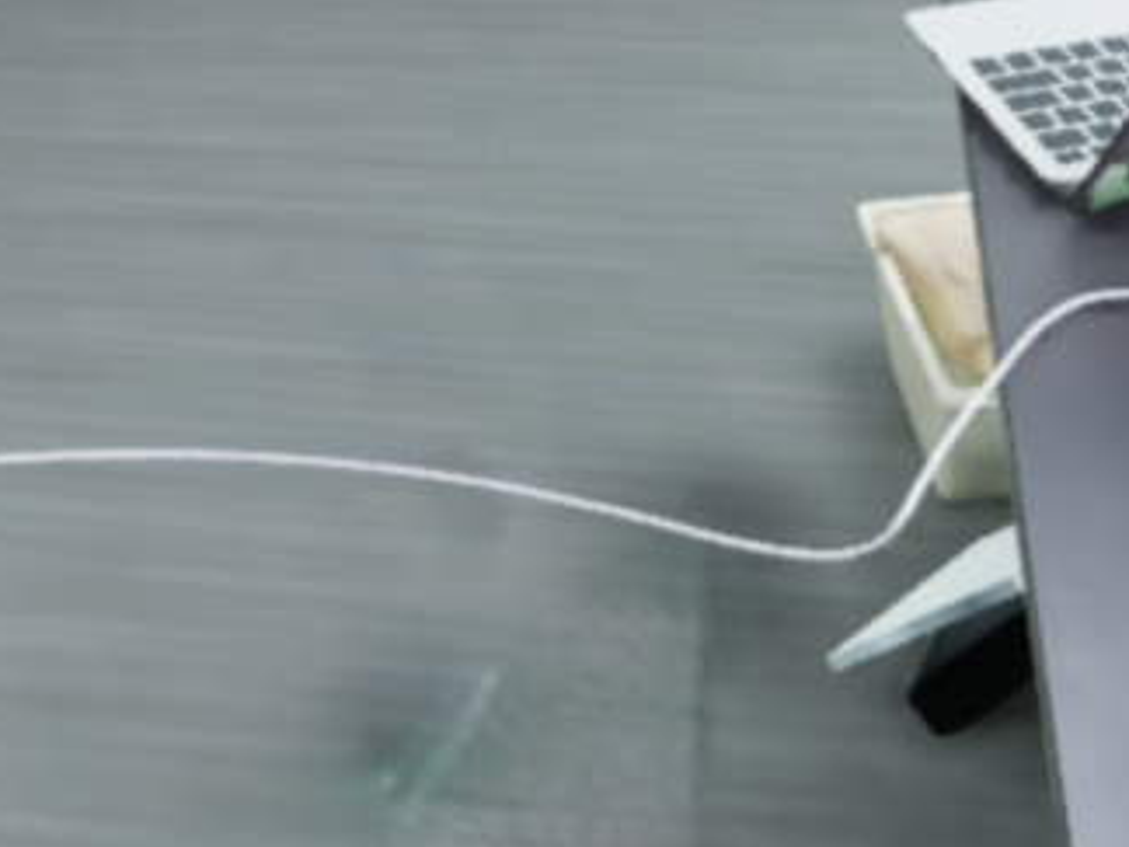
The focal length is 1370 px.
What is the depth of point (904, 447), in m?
1.58
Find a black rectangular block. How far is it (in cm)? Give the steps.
Location: (977, 670)
Endpoints: (916, 589), (1003, 701)
Size in pixels = sqrt((1003 - 916)^2 + (701 - 589)^2) = 142 px
Physical size ≈ 13.4 cm
Depth = focal length * physical size / size in pixels = 1370 * 13.4 / 142 = 129.3 cm
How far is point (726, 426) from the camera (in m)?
1.61
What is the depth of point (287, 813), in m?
1.25
